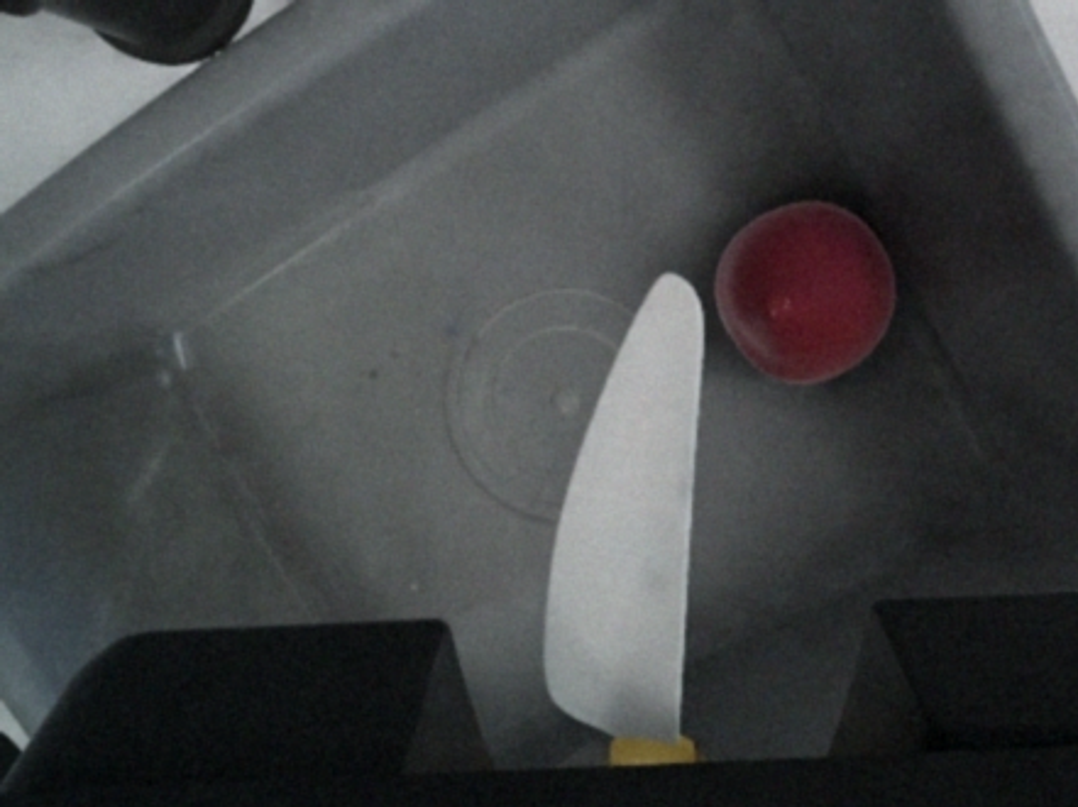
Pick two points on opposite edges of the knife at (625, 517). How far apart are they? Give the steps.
Physical size ≈ 2.2 cm
Edges: (560, 516), (691, 519)
Size in the image = sqrt((691 - 560)^2 + (519 - 516)^2) = 131 px
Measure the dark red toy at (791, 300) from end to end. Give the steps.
Physical size ≈ 3.9 cm
Edges: (733, 340), (879, 242)
Size in the image = sqrt((879 - 733)^2 + (340 - 242)^2) = 176 px
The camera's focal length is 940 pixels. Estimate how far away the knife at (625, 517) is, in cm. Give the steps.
Distance from the camera = focal length * physical size / size in the image = 940 * 2.2 / 131 = 15.8 cm
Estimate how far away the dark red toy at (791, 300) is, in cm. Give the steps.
Distance from the camera = focal length * physical size / size in the image = 940 * 3.9 / 176 = 20.8 cm
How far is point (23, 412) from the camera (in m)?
0.22
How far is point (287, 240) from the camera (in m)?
0.24
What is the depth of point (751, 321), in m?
0.20
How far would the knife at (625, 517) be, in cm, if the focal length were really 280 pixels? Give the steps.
Distance from the camera = focal length * physical size / size in the image = 280 * 2.2 / 131 = 4.7 cm
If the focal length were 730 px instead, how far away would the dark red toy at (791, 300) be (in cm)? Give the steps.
Distance from the camera = focal length * physical size / size in the image = 730 * 3.9 / 176 = 16.2 cm
